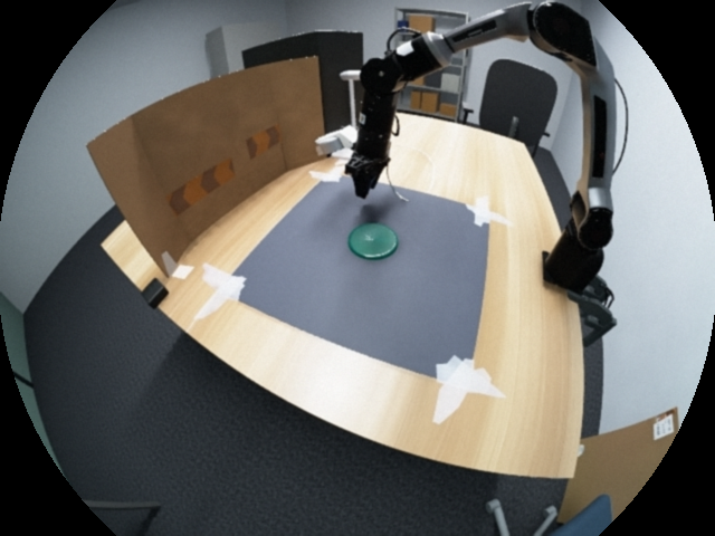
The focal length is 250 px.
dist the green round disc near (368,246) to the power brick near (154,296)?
397 millimeters.
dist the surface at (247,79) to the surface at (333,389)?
589 millimeters.
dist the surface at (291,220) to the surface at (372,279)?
218 millimeters.
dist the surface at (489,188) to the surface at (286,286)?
548 millimeters.
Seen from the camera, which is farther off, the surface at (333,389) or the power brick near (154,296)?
The power brick near (154,296).
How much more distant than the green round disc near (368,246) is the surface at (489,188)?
144 millimeters.
